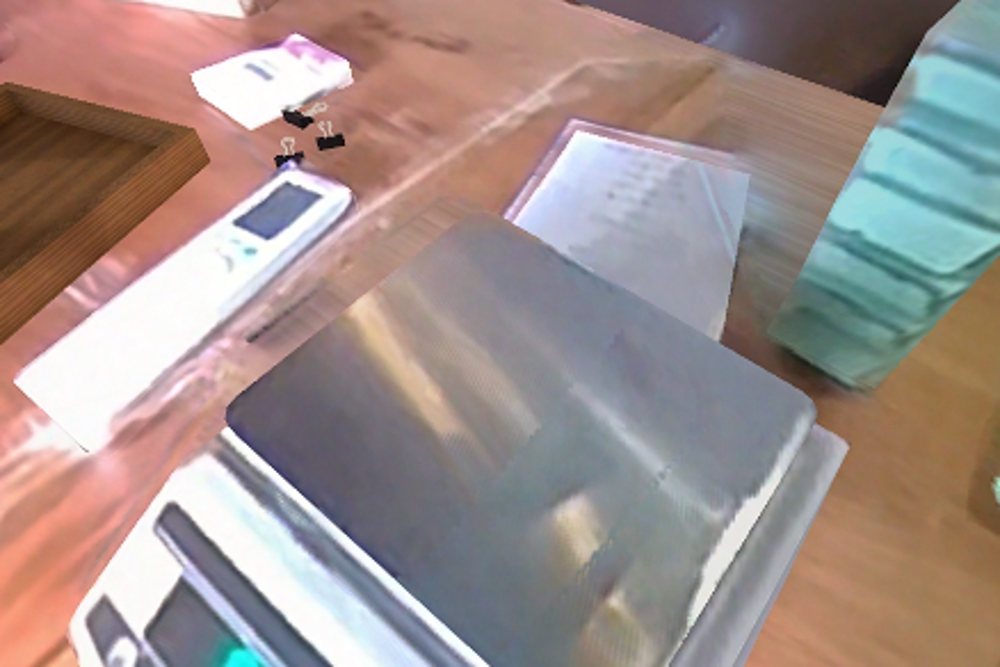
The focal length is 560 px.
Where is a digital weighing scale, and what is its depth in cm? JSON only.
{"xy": [585, 581], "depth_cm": 17.7}
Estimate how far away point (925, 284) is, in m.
0.24
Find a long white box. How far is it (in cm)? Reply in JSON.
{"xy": [128, 380], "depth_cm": 26.9}
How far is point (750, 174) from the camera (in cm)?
39.8
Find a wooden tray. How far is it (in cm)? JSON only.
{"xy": [142, 195], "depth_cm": 35.2}
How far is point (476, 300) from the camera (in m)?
0.24
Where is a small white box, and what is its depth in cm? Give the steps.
Location: (270, 90)
Edge pixels: (213, 104), (337, 55)
Apparent size = √((337 - 213)² + (104 - 55)²) = 133 px
Actual size ≈ 10.3 cm
Distance = focal length · actual size / apparent size = 560 · 10.3 / 133 = 43.4 cm
